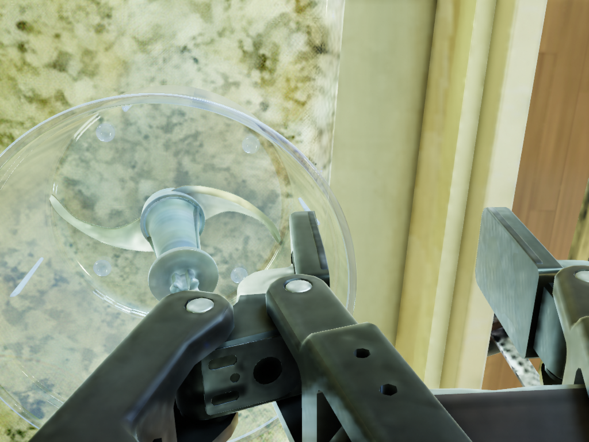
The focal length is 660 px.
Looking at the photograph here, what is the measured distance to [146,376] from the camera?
0.10 meters

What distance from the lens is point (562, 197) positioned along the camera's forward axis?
1.36 meters

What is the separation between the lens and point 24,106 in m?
0.30

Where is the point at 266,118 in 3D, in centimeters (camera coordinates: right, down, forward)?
(-1.3, -4.9, 31.5)

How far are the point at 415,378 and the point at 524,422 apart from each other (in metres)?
0.02

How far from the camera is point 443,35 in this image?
429 millimetres

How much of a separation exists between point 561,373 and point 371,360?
0.06 metres

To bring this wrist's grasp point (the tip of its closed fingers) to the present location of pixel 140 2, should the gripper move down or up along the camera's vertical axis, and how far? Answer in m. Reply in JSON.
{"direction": "up", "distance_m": 0.102}

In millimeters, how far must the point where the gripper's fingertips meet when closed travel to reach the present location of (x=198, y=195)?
146

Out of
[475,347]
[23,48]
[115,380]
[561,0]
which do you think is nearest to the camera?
[115,380]

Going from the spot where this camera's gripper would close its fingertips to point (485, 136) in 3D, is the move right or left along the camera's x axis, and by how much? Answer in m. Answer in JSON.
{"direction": "right", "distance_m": 0.087}

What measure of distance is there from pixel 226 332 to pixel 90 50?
220 millimetres

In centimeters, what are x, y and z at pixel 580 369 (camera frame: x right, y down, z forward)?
(4.4, 2.3, 10.2)

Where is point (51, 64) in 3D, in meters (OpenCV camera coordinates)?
(-0.109, -0.071, 0.295)

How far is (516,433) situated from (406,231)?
407 mm

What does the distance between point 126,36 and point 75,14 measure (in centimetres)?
2.3

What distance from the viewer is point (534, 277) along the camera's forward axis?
0.444ft

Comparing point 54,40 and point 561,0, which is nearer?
point 54,40

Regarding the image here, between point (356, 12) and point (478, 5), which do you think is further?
point (356, 12)

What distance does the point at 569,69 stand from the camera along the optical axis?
4.176 ft

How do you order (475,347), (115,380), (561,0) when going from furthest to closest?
(561,0) > (475,347) > (115,380)

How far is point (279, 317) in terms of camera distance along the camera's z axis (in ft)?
0.38

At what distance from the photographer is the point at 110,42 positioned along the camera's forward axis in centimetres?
29.5

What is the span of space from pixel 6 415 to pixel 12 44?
19.2 cm

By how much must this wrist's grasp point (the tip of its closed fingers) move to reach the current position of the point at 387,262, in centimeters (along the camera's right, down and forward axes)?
(4.4, 2.7, 32.6)

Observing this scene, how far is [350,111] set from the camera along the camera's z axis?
1.503 feet

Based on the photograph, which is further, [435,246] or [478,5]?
[435,246]
